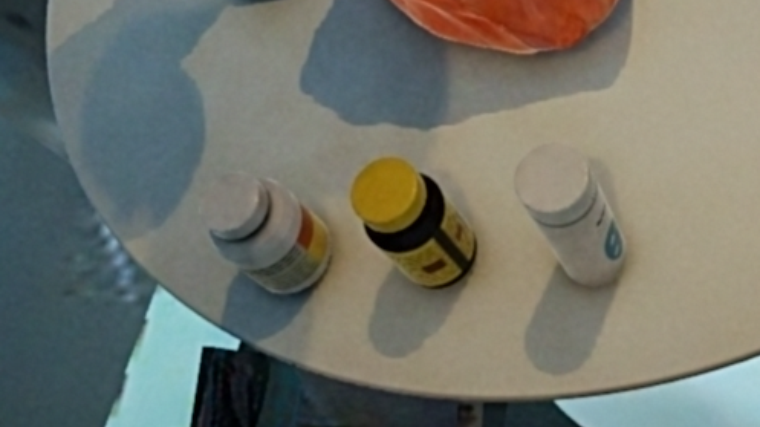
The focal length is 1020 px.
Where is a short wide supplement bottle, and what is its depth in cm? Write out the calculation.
Location: (285, 228)
Edge pixels: (247, 274), (304, 206)
Apparent span = sqrt((304 - 247)**2 + (274 - 206)**2) = 89 px
Actual span ~ 5.5 cm
Distance = focal length * actual span / apparent span = 1020 * 5.5 / 89 = 63.0 cm
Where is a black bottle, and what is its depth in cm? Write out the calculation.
Location: (444, 248)
Edge pixels: (396, 264), (458, 210)
Apparent span = sqrt((458 - 396)**2 + (264 - 210)**2) = 82 px
Actual span ~ 5.0 cm
Distance = focal length * actual span / apparent span = 1020 * 5.0 / 82 = 62.2 cm
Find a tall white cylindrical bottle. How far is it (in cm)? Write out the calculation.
Location: (578, 247)
Edge pixels: (556, 255), (616, 222)
Apparent span = sqrt((616 - 556)**2 + (255 - 222)**2) = 68 px
Actual span ~ 4.0 cm
Distance = focal length * actual span / apparent span = 1020 * 4.0 / 68 = 60.0 cm
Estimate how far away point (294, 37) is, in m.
0.800
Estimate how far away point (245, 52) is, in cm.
80.7
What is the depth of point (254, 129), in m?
0.766
